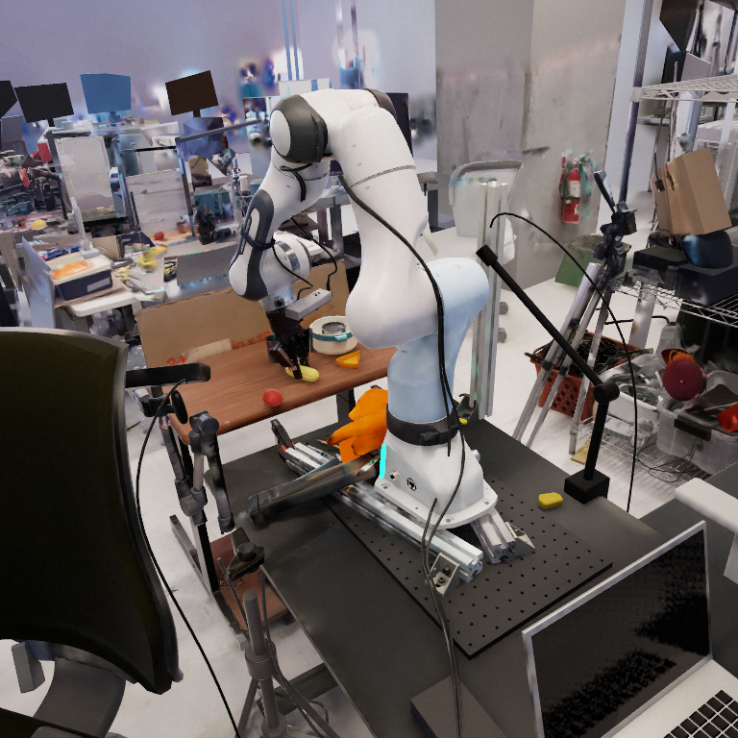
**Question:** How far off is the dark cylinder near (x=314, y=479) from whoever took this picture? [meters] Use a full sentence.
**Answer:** From the lens, the dark cylinder near (x=314, y=479) is about 1.16 meters away.

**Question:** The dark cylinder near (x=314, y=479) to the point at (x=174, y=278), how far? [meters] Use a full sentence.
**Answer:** The dark cylinder near (x=314, y=479) and the point at (x=174, y=278) sit about 1.49 meters from each other.

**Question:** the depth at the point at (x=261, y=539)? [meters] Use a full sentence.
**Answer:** Seen from the camera, the point at (x=261, y=539) lies at a depth of 1.12 meters.

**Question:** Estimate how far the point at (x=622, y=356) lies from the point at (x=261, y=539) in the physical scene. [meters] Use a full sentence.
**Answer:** A straight line from the point at (x=261, y=539) to the point at (x=622, y=356) would be 1.94 meters long.

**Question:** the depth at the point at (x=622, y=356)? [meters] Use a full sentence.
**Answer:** The distance between the lens and the point at (x=622, y=356) is 2.59 meters.

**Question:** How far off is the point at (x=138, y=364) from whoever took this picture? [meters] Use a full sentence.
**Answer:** From the viewpoint of this photo, the point at (x=138, y=364) is 1.83 meters away.

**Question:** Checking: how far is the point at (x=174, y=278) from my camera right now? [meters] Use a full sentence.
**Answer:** In camera coordinates, the point at (x=174, y=278) has a depth of 2.40 meters.

